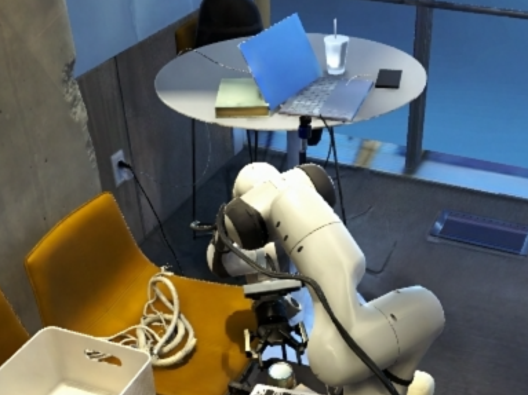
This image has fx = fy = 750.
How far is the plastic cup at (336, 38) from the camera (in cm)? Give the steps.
Real size ≈ 16.7 cm
Opposite edges: (336, 19), (336, 73)
Size in the image = 73 - 19 = 54 px
Distance from the camera = focal length · real size / size in the image = 750 · 16.7 / 54 = 231.9 cm
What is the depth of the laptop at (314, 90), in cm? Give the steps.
Real size ≈ 37.2 cm
Opposite edges: (253, 36), (350, 122)
Size in the image = √((350 - 253)² + (122 - 36)²) = 130 px
Distance from the camera = focal length · real size / size in the image = 750 · 37.2 / 130 = 214.6 cm
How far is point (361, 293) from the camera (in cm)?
316.2
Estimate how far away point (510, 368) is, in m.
2.78
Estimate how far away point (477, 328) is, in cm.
296.8
